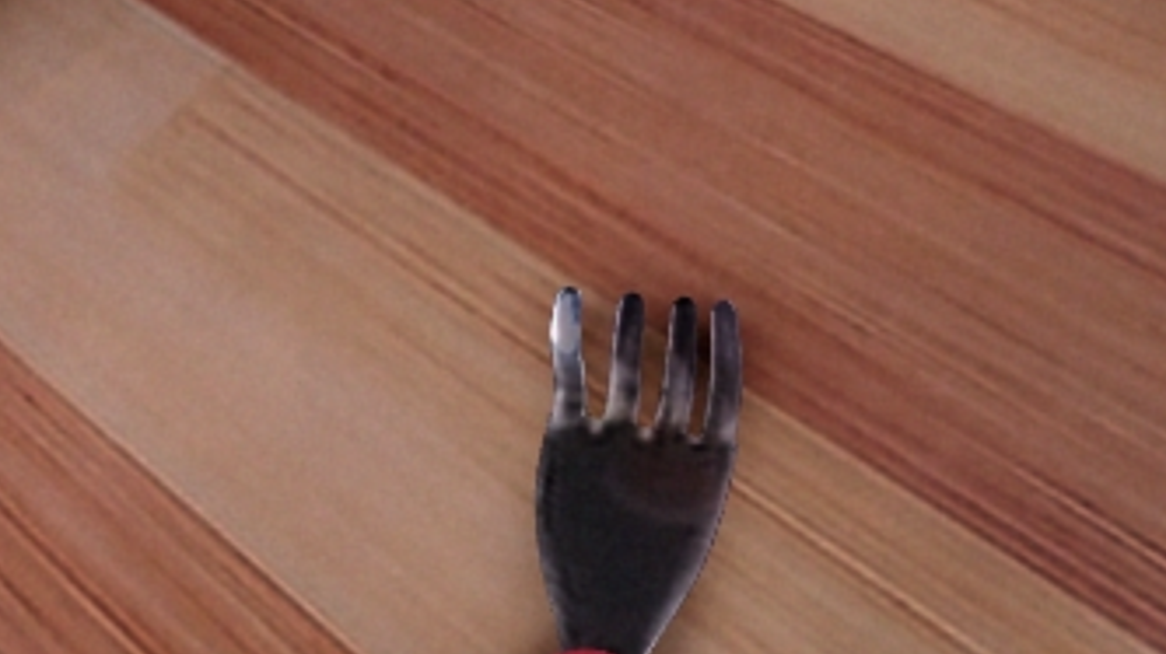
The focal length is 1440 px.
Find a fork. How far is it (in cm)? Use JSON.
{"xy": [614, 536], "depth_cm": 18.2}
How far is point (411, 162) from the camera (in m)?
0.224
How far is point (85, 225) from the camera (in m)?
0.227
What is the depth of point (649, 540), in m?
0.182
